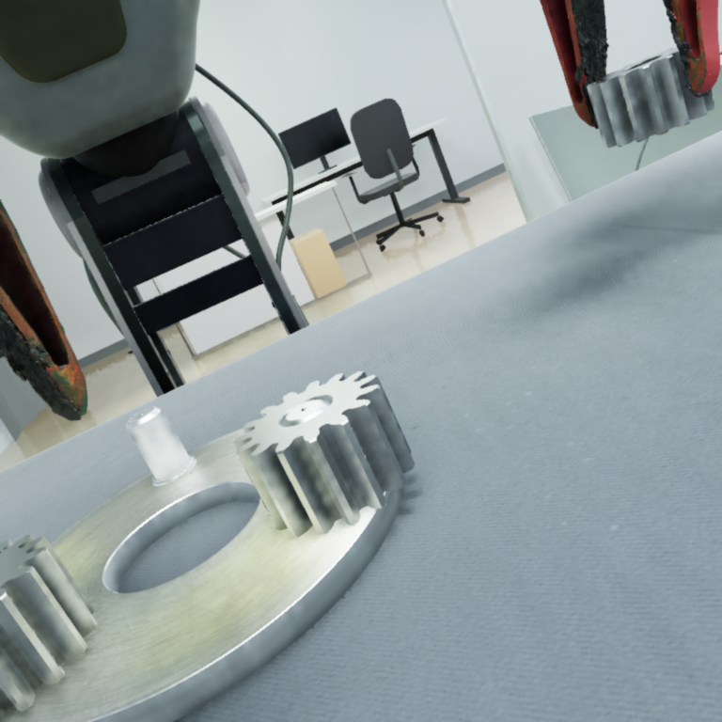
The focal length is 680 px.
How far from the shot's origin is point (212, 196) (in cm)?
68.9

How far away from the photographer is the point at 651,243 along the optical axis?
0.971 feet

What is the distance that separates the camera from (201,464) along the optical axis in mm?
251

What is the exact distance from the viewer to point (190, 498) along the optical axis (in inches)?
9.09

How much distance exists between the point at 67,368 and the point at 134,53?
0.47m

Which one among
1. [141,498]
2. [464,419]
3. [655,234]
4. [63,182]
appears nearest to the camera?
[464,419]

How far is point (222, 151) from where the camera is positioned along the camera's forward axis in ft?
2.19

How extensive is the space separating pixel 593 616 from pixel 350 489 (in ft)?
0.22

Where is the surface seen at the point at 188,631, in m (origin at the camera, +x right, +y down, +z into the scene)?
(-0.040, 0.062, 0.157)

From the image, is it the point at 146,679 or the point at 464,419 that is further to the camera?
the point at 464,419

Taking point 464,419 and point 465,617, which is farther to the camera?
point 464,419

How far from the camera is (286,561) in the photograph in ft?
0.55

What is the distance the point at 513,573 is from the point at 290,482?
2.36 inches

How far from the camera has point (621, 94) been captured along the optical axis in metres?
0.26

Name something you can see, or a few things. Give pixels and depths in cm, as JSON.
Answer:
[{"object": "metal planetary gear", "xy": [642, 110], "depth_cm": 26.0}]

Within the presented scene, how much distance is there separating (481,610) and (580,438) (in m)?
0.06

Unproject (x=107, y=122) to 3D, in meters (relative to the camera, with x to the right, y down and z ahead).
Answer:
(-0.217, -0.204, 0.587)

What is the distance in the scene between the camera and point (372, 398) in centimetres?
17.5
